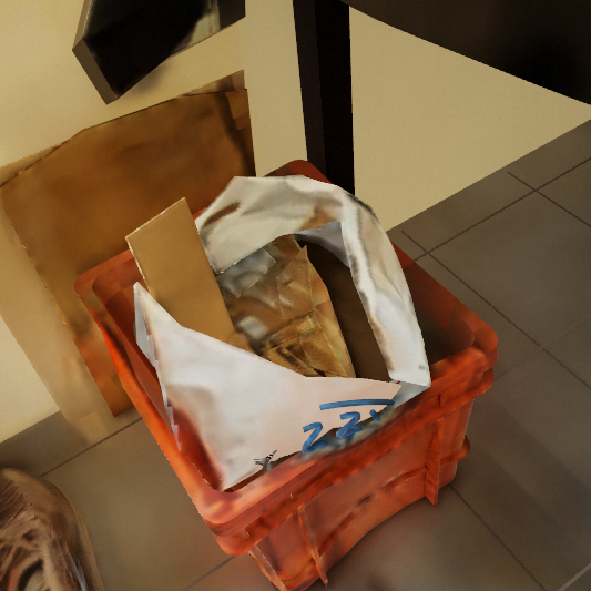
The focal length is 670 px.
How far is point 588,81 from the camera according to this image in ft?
1.04

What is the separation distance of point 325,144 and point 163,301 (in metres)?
0.35

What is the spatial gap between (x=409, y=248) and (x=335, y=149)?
0.34 m

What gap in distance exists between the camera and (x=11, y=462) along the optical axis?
3.097 ft

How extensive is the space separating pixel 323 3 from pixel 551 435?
619mm

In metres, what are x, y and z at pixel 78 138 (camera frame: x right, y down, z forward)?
(-0.238, -0.172, 0.725)

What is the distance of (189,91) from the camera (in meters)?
0.77

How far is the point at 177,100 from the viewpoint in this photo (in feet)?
2.51

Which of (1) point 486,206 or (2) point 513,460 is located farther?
(1) point 486,206

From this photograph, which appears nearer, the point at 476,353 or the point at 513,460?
the point at 476,353

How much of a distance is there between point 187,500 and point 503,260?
63.6 centimetres

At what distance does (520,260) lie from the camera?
1.11m

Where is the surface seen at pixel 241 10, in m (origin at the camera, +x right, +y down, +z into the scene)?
(-0.058, -0.305, 0.712)

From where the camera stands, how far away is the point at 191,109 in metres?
0.78

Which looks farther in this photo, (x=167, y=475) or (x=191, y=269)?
(x=167, y=475)

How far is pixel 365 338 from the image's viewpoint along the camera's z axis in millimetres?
691

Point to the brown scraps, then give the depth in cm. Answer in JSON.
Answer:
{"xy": [306, 335], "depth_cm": 66.1}

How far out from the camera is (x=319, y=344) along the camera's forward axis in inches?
25.64
